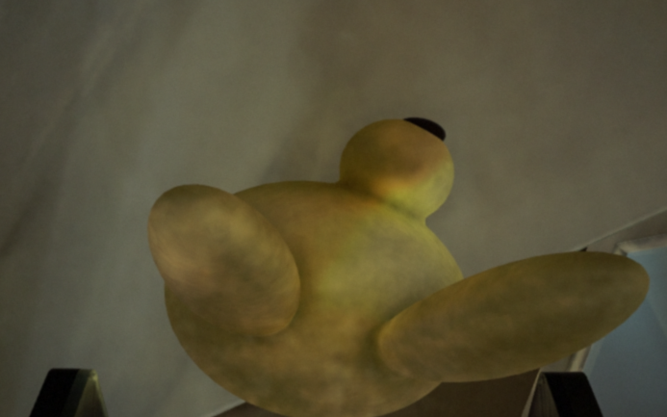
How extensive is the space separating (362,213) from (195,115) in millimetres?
104

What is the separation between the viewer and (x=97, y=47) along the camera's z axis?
0.211 metres

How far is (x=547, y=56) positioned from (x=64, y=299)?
0.161 metres

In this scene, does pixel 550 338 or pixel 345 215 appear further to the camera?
pixel 345 215

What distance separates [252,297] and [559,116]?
155 millimetres

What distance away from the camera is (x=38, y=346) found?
19.9 centimetres

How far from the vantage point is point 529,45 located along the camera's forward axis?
0.698 feet

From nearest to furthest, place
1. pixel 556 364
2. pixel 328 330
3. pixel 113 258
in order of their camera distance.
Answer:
pixel 328 330, pixel 113 258, pixel 556 364

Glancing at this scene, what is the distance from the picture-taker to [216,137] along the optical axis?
208 mm

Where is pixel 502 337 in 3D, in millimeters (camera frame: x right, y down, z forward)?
(20, 15, 82)

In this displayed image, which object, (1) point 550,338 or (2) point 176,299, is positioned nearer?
(1) point 550,338

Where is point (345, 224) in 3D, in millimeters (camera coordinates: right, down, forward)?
(2, 3, 117)

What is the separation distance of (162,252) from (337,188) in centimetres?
5.7

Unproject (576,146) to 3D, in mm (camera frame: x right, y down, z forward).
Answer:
(73, -18, 209)

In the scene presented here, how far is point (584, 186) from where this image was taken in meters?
0.208

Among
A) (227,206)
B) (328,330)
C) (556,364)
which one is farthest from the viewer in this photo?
(556,364)

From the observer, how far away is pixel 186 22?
0.212 m

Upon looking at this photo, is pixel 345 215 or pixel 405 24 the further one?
pixel 405 24

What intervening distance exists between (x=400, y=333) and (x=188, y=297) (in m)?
0.031

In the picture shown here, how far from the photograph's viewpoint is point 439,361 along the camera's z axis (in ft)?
0.310

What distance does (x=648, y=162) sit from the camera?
20.9 cm

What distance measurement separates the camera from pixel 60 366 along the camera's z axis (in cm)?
19.9

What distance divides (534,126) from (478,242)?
1.54 inches
